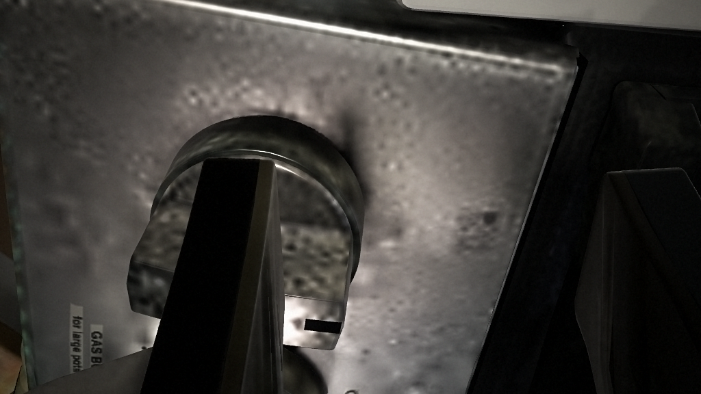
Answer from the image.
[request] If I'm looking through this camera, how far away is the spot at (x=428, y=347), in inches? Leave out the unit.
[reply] 8.7
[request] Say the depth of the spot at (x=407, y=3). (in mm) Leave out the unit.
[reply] 166
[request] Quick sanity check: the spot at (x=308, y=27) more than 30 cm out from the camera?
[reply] no
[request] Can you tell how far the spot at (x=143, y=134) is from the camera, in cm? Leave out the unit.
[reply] 18.9
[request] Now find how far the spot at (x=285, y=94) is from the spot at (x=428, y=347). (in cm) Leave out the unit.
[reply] 8.7
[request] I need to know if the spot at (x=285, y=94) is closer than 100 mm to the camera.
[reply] no
